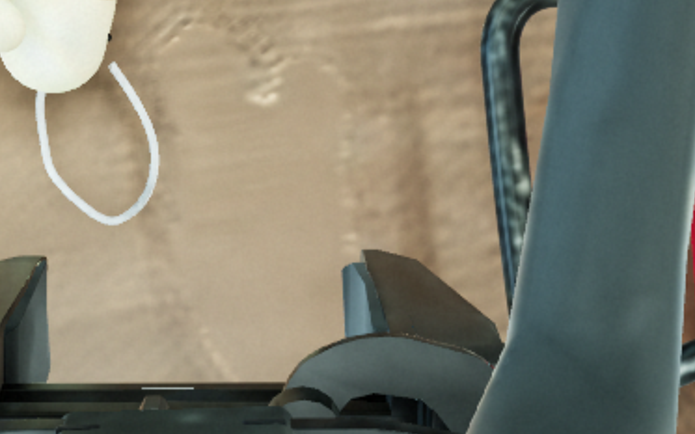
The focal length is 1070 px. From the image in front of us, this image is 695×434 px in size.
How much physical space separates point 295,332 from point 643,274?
0.240 m

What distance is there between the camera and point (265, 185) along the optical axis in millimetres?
272

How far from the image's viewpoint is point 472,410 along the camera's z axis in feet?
0.459

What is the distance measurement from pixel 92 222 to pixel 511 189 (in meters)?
0.105

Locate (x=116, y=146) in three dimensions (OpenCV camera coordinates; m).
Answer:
(-0.058, -0.018, 0.264)

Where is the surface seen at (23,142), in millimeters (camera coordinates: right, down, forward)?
(-81, -18, 261)

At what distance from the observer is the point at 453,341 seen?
146mm

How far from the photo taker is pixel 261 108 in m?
0.268

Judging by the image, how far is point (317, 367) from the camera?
0.448 ft

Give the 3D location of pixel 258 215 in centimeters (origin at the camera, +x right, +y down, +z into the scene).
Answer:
(-2.3, -0.1, 27.3)

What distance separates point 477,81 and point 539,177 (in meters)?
0.233

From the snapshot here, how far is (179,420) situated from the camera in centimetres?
12.8

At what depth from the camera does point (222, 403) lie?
148 mm

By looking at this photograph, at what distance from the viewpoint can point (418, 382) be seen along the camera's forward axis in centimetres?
13.8

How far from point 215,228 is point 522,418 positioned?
234 mm

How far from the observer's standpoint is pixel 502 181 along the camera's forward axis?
23.6 centimetres
